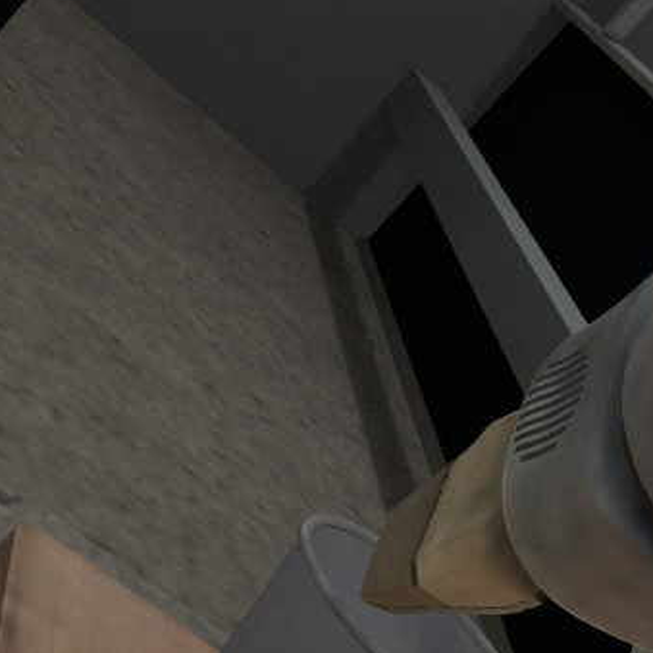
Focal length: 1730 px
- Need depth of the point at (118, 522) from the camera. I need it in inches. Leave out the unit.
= 80.4
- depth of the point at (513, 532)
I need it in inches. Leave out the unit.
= 16.1
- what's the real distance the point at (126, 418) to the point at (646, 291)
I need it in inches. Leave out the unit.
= 77.6
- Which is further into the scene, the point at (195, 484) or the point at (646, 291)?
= point at (195, 484)
